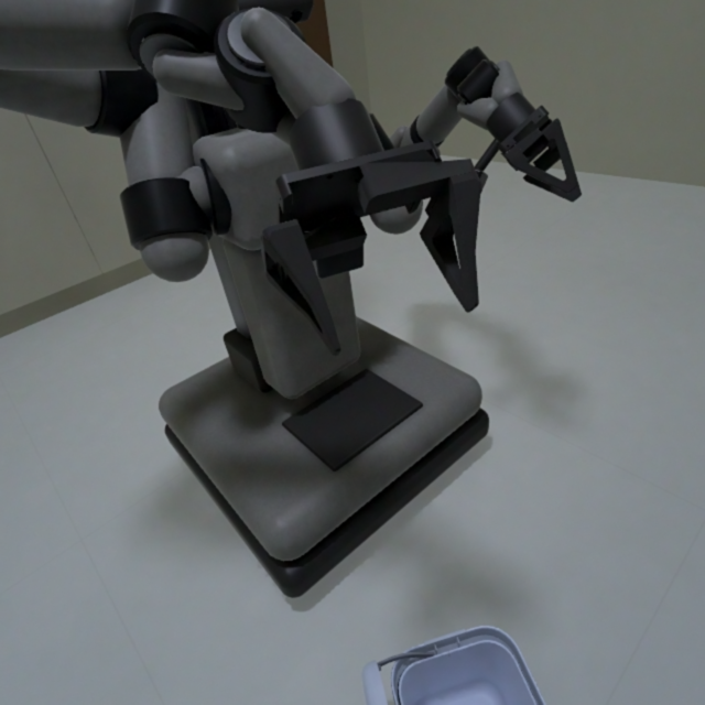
> What is the depth value of pixel column 285, row 588? Tell me briefly.
Close to 0.693 m.
> pixel column 192, row 272 vs pixel column 343, row 486, which is further away
Answer in a sentence.
Pixel column 343, row 486 sits farther back.
> Which is at less depth: pixel column 498, row 632 or pixel column 347, row 243? Answer in a sentence.
Pretty sure it's pixel column 347, row 243.
> In three-dimensional space, how far apart are pixel column 192, row 272 and pixel column 347, row 243? Answer in a sentence.
I get 0.311 m.
> Looking from the camera, how much further away is pixel column 82, row 84 than pixel column 274, row 76? Tell me briefly.
0.197 m farther.
